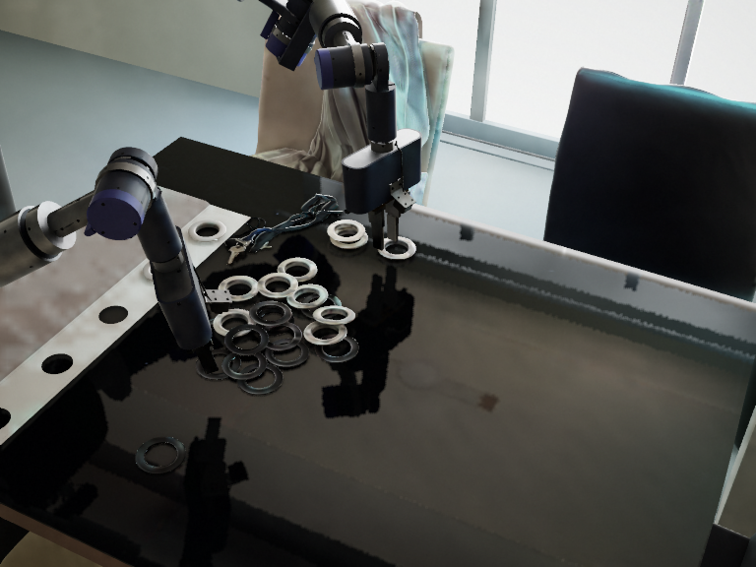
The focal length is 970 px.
Question: Out of the keys and the grey ring seen at x=141, y=450, which is closer in?
Answer: the grey ring

Question: Jaw opening for the grey ring seen at x=141, y=450?
Answer: 0.07 m

Question: Could you tell me how far apart the grey ring seen at x=141, y=450 and the keys seen at x=262, y=238 really are?
Answer: 0.51 m

